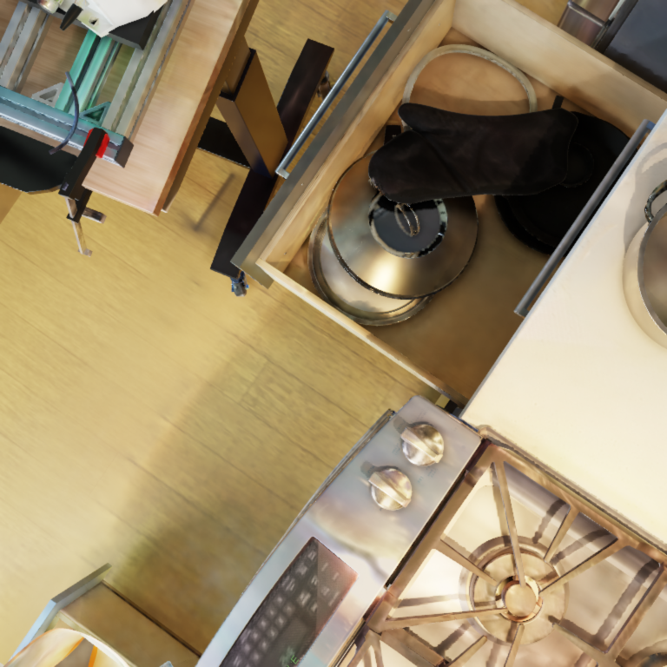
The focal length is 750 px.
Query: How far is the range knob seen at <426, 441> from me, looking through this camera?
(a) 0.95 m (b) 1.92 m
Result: a
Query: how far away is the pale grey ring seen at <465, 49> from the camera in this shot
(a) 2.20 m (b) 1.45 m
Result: b
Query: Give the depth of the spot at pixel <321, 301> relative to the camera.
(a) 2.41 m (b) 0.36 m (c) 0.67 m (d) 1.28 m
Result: d
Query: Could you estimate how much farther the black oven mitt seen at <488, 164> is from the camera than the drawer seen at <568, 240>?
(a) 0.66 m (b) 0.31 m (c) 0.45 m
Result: b
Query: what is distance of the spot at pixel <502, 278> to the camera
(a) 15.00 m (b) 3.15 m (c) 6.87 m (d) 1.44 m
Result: d
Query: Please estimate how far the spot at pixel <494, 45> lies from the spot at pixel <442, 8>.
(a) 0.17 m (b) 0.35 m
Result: a
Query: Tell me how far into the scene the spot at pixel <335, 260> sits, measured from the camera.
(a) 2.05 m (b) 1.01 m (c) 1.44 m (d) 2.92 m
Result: c
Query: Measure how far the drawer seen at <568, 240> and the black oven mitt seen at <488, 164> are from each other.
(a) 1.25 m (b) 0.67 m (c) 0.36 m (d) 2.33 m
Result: c
